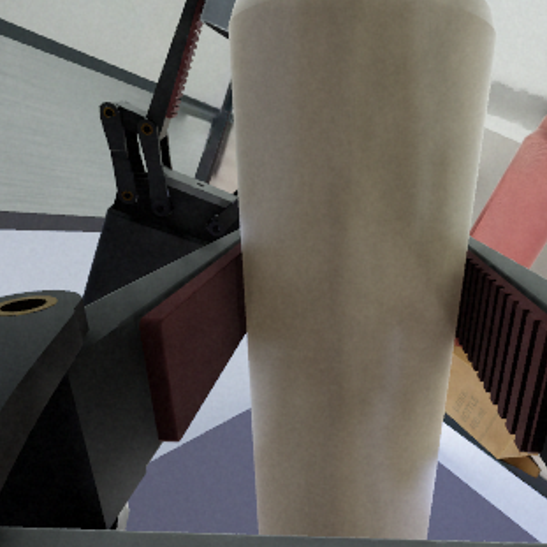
Query: What is the depth value of pixel [447, 166]? Tell me briefly.
Result: Depth: 6.9 cm.
Query: Find the distance between pixel [320, 479] and pixel [343, 278]. Tell me briefly.
Result: Estimated: 5.1 cm.
Query: What is the distance between the camera and pixel [247, 264]? Tell me briefly.
Result: Estimated at 9.2 cm.
Query: In terms of depth, which comes first from the camera: pixel [384, 113] or pixel [320, 479]? Answer in a sentence.
Result: That would be pixel [384, 113].
Query: What's the 3D distance pixel [440, 324] to pixel [384, 113]? Tell me briefly.
Result: About 4.5 cm.
Query: At what distance from the camera does pixel [423, 333] appear? Tell me briefly.
Result: Maybe 7.8 cm.
